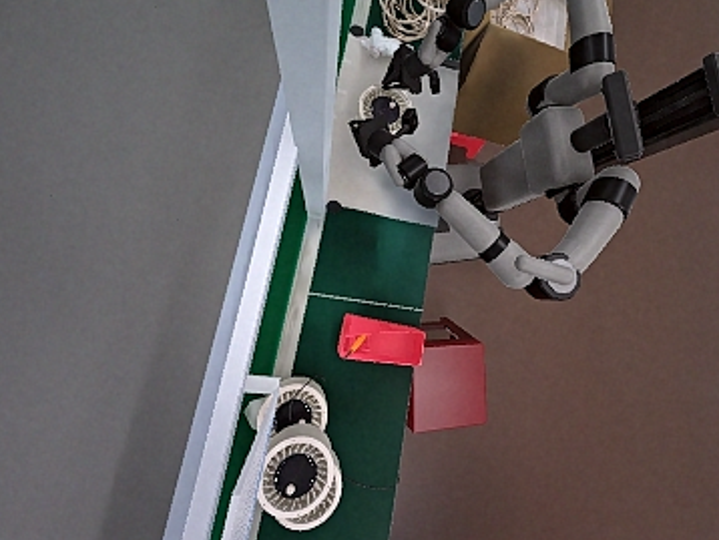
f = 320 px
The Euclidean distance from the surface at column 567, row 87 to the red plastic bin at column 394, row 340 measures 734 mm.
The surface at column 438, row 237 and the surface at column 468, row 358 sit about 548 mm from each other.
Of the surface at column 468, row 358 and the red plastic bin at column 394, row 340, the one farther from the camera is the surface at column 468, row 358.
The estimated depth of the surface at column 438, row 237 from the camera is 1429 mm.
